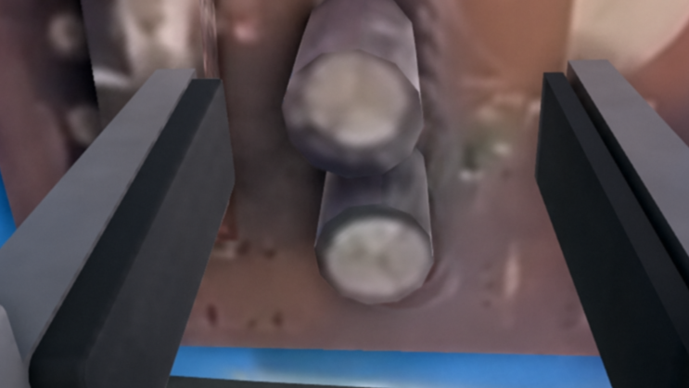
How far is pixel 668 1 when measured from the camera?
0.099m

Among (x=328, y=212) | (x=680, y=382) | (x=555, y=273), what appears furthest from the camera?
(x=555, y=273)

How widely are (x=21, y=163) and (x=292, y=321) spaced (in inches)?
1.81

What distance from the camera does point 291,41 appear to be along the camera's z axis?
102mm

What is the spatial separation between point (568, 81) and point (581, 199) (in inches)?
0.80

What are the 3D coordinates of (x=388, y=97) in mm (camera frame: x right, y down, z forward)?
(4, -10, 80)

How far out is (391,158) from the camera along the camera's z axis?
83 mm

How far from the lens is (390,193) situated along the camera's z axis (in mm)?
92

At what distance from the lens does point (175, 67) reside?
0.316ft

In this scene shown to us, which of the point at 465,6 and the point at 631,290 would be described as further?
the point at 465,6

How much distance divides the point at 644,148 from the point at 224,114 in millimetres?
42

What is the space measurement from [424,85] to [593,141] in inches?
1.65

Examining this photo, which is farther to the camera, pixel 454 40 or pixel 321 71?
pixel 454 40

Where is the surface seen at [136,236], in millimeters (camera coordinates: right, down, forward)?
(-14, 3, 55)

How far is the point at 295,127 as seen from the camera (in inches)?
3.23

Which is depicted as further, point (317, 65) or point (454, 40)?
point (454, 40)

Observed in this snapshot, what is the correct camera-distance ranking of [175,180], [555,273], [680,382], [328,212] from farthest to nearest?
[555,273] > [328,212] > [175,180] > [680,382]

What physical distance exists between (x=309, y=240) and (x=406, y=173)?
0.024m

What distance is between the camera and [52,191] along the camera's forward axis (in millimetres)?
60

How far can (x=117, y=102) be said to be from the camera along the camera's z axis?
0.323 ft

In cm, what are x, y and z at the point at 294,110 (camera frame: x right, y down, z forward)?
(-0.5, -0.9, 8.1)

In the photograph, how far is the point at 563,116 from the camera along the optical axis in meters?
0.071
